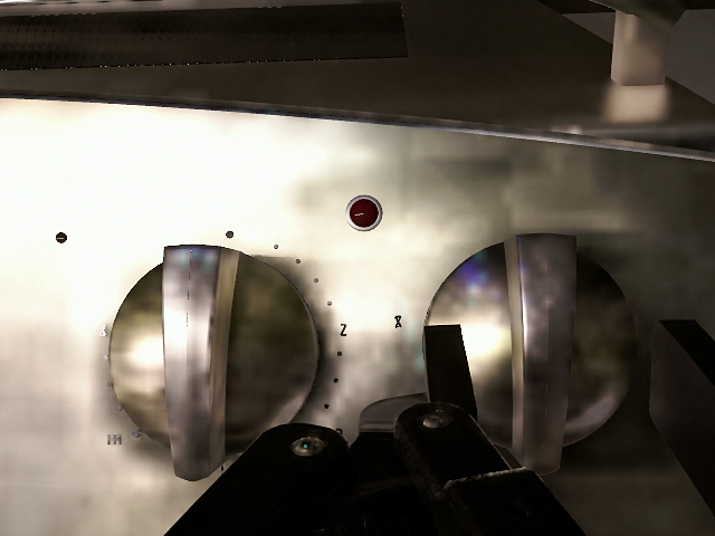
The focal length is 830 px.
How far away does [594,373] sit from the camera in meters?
0.195

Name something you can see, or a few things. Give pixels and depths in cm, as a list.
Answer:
- stove knob (173,353): 18.0 cm

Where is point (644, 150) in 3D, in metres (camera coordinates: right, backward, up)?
(0.074, -0.216, 0.030)

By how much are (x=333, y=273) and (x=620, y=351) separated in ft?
0.241

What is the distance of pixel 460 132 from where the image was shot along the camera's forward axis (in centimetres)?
21.9

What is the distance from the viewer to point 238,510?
10.2 cm

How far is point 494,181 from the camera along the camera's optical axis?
0.217m

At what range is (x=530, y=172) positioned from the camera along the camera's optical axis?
21.7cm

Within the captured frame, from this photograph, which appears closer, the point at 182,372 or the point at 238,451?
the point at 182,372

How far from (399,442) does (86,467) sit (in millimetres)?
126

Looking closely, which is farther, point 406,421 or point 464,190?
point 464,190

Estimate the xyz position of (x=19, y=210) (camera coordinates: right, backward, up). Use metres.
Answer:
(-0.090, -0.223, 0.015)

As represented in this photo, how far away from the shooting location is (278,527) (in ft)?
0.334

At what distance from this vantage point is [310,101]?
33.2 cm

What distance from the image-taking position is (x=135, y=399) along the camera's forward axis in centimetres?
20.1

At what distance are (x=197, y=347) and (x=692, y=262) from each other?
125 mm

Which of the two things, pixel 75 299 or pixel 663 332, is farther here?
pixel 75 299

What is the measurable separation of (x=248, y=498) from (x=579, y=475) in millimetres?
127
